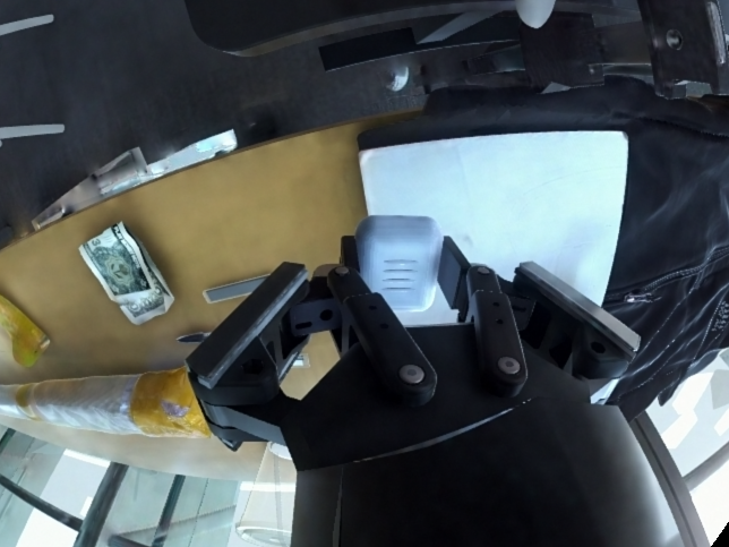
need to line the fingers up with the long roll @ (169, 413), which way, left or right? -> Left
Would the dollar bill @ (140, 296) remain out ahead of the end effector after it moves 12 centimetres forward? -> No
You're looking through the wrist camera. How would you move to aim straight at the dollar bill @ (140, 296)? Spell it out. -> Twenty centimetres left, seven centimetres down
